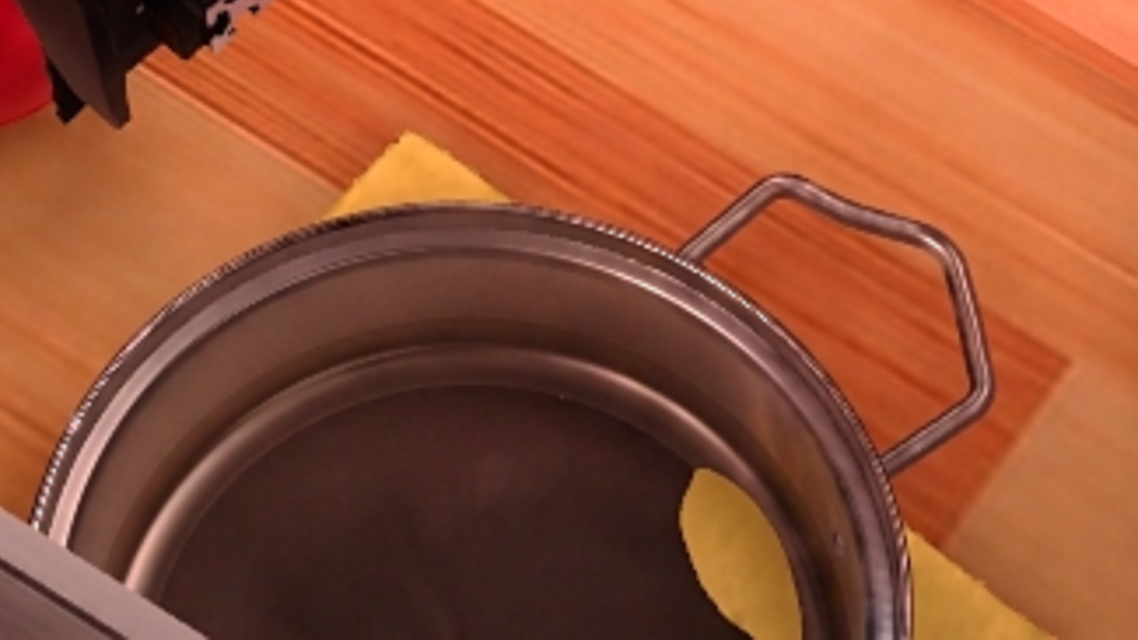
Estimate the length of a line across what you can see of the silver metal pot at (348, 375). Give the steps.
Physical size ≈ 10.5 cm
Edge pixels: (80, 405), (990, 405)
Apparent size = 990 - 80 = 910 px
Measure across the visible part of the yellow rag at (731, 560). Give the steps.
Physical size ≈ 1.1 cm
Edge pixels: (696, 575), (780, 541)
Apparent size = sqrt((780 - 696)^2 + (575 - 541)^2) = 91 px
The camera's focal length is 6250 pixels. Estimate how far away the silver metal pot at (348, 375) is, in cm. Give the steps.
Depth = focal length * physical size / apparent size = 6250 * 10.5 / 910 = 72.1 cm
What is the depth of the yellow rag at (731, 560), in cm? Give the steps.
Depth = focal length * physical size / apparent size = 6250 * 1.1 / 91 = 75.5 cm
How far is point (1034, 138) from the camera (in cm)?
76.9
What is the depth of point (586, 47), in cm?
78.0
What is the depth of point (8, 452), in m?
0.763
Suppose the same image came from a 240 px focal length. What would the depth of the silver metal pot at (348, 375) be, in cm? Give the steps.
Depth = focal length * physical size / apparent size = 240 * 10.5 / 910 = 2.8 cm
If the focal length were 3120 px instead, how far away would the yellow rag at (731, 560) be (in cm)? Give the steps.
Depth = focal length * physical size / apparent size = 3120 * 1.1 / 91 = 37.7 cm
